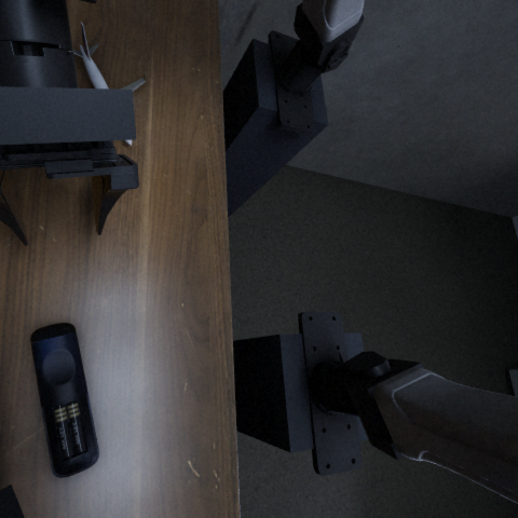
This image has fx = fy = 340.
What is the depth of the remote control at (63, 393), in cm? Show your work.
True size ~ 13.7 cm
Edge pixels: (51, 325), (77, 473)
Apparent size = sqrt((77 - 51)**2 + (473 - 325)**2) = 150 px
Distance from the camera = focal length * true size / apparent size = 340 * 13.7 / 150 = 31.1 cm
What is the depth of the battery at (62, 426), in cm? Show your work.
True size ~ 4.5 cm
Edge pixels: (59, 405), (68, 456)
Apparent size = sqrt((68 - 59)**2 + (456 - 405)**2) = 52 px
Distance from the camera = focal length * true size / apparent size = 340 * 4.5 / 52 = 29.4 cm
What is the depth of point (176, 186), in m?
0.449
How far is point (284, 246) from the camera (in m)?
1.578
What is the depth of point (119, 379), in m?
0.359
